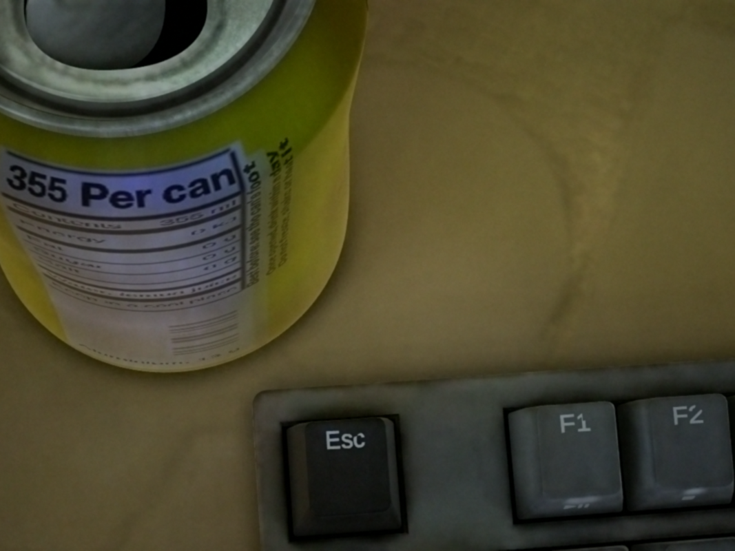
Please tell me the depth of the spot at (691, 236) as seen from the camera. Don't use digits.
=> three hundred forty-two millimetres
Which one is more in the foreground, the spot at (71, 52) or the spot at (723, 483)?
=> the spot at (71, 52)
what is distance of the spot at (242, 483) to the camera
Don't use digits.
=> three hundred twenty-four millimetres
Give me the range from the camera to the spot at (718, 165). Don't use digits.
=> three hundred forty-six millimetres
